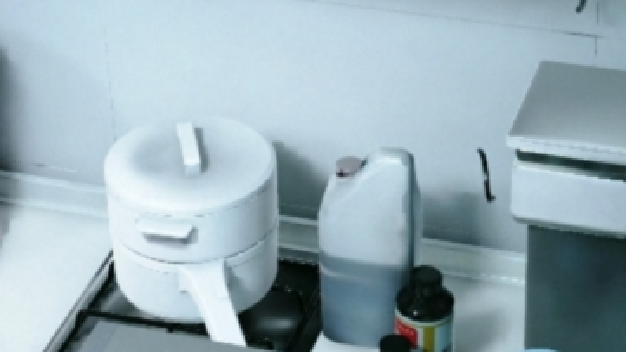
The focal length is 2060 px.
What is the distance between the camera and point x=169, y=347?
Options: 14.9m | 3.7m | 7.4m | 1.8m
1.8m
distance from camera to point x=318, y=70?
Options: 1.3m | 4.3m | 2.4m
2.4m
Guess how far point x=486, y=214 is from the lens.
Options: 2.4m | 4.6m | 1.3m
2.4m
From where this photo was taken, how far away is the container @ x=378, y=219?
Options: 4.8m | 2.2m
2.2m
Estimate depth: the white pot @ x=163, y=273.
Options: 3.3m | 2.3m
2.3m
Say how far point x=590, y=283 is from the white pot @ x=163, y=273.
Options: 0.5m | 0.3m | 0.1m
0.5m
